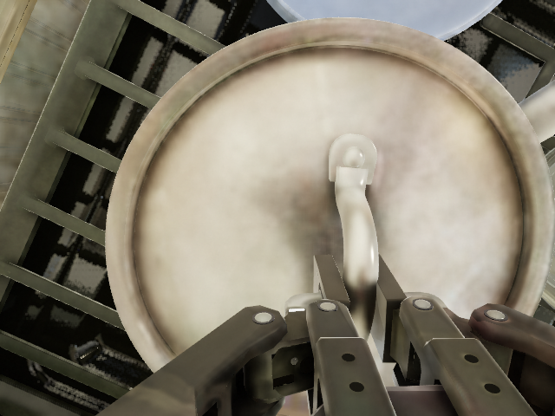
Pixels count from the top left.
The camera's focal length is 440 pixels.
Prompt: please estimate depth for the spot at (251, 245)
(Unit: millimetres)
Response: Approx. 180 mm.

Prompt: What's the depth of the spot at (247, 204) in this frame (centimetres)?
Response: Approx. 17.7 cm.

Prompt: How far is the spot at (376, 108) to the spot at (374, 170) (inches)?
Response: Approx. 1.0 in.

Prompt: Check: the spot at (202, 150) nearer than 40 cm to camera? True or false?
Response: True.

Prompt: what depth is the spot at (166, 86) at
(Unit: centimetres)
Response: Approx. 34.1 cm.

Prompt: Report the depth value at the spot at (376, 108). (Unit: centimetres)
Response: Approx. 17.6 cm.

